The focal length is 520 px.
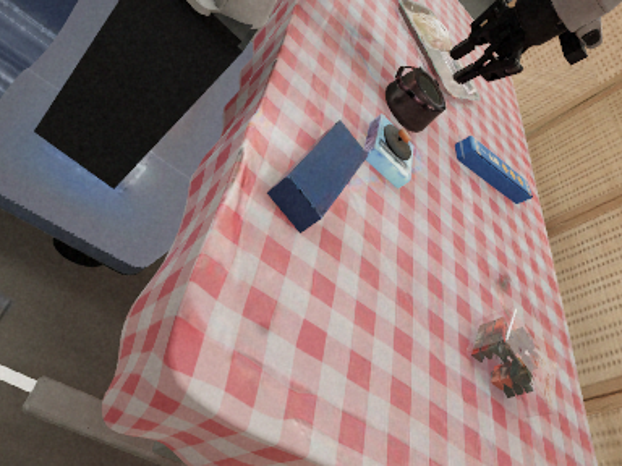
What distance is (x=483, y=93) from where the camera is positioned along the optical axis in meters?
1.267

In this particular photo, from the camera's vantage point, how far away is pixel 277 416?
0.425 meters

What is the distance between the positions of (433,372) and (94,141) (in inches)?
22.83

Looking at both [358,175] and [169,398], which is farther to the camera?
[358,175]

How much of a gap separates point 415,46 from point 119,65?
24.75 inches

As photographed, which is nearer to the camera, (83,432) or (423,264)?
(423,264)

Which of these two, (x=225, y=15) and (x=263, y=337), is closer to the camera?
(x=263, y=337)

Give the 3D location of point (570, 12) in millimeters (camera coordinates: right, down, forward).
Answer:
(347, -295, 685)

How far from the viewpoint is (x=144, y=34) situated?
2.101ft

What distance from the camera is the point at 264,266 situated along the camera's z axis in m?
0.491

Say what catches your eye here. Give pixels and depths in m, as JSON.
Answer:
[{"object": "long blue cookie package", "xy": [478, 157], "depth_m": 0.939}, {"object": "clear container", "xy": [517, 390], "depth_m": 0.654}, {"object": "light blue box", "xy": [374, 157], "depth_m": 0.706}, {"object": "black teapot", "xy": [408, 104], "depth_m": 0.817}]

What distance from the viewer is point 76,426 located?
0.999 metres

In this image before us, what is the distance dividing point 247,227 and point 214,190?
80 millimetres

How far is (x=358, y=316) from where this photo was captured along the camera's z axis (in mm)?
554

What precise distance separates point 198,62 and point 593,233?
115.8 centimetres

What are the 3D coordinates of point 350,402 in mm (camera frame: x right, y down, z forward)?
(38, 160, 490)

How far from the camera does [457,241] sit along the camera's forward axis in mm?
801

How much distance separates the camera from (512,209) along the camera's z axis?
1.043m
